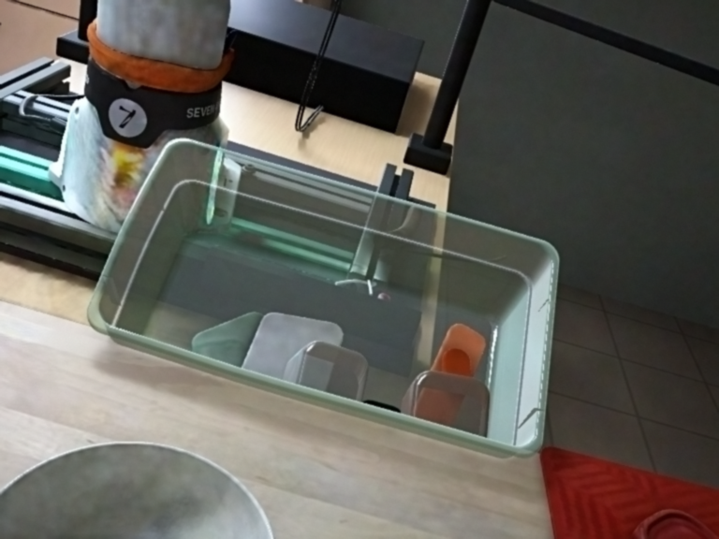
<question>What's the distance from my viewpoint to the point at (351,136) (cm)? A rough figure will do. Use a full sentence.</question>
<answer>The point at (351,136) sits 122 cm from the camera.</answer>
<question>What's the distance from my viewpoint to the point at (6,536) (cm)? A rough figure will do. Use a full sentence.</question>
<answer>The point at (6,536) sits 38 cm from the camera.</answer>
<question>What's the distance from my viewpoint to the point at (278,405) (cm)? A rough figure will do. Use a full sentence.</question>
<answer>The point at (278,405) sits 56 cm from the camera.</answer>
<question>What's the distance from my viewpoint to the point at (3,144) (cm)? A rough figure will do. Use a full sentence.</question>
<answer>The point at (3,144) sits 87 cm from the camera.</answer>
